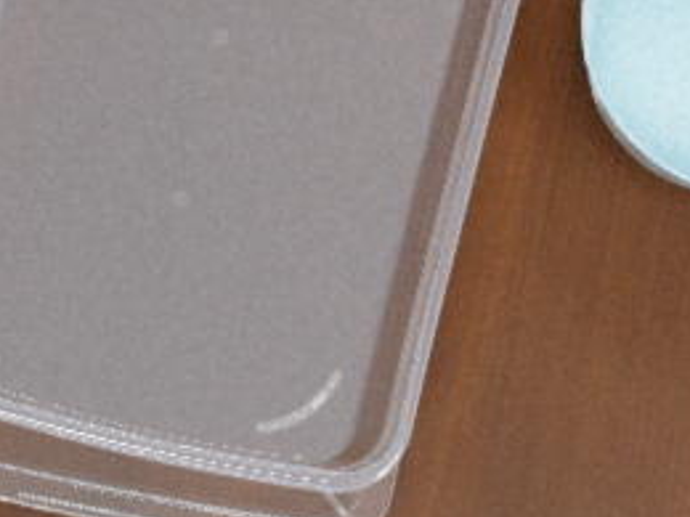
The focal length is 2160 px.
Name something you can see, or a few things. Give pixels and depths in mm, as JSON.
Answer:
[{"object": "clear plastic bin", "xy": [134, 125], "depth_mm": 760}]

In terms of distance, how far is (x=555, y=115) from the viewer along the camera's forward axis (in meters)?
0.785

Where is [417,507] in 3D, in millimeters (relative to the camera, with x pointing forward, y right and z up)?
(755, 25, -87)

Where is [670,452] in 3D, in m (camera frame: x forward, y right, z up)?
(0.765, 0.116, -0.069)

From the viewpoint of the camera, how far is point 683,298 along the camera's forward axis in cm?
77.6

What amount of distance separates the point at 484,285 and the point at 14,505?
0.592ft

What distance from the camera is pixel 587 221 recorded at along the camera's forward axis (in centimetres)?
77.8

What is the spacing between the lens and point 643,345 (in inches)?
30.37

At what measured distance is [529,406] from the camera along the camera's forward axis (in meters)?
0.764

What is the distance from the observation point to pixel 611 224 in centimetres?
77.9

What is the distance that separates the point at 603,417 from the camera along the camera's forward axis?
0.766 m

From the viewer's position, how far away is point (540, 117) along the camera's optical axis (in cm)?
78.4
